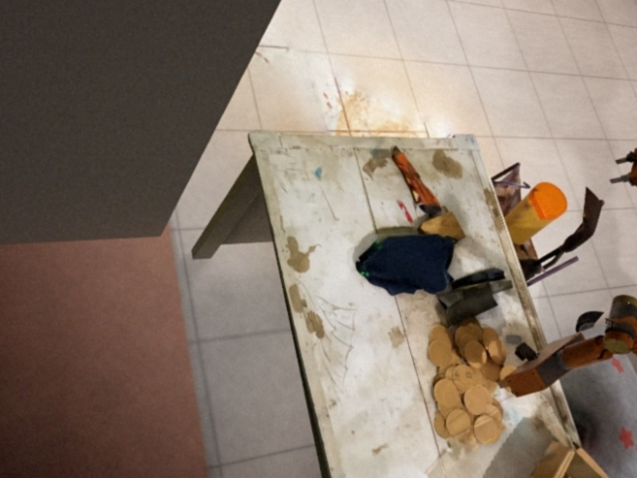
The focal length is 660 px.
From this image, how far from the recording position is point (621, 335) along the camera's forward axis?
3.575 feet

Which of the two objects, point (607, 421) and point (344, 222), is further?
point (607, 421)

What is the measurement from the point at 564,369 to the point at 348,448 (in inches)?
16.76

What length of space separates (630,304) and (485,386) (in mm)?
364

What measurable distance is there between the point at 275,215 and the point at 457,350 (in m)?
0.472

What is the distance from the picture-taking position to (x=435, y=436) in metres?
1.283

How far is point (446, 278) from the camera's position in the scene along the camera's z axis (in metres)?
1.419

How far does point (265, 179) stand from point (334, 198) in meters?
0.157

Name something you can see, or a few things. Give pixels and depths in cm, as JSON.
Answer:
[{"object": "wooden block", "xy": [455, 231], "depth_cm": 148.2}, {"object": "navy blue cloth", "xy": [423, 257], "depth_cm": 140.0}, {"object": "tan disc", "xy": [441, 393], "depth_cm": 131.2}, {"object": "chair", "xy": [589, 219], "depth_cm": 175.0}]

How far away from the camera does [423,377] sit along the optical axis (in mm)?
1323

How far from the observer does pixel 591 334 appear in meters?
1.782

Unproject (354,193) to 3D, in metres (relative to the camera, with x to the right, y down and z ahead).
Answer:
(0.078, -0.099, 1.431)

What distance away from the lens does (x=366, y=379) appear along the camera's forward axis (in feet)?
4.168

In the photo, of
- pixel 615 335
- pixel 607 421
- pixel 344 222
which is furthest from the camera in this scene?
pixel 607 421

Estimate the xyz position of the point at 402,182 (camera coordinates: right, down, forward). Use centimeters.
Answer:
(19.2, -12.8, 149.8)

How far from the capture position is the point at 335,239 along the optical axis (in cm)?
136.7

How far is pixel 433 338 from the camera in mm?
1365

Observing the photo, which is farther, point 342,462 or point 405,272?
point 405,272
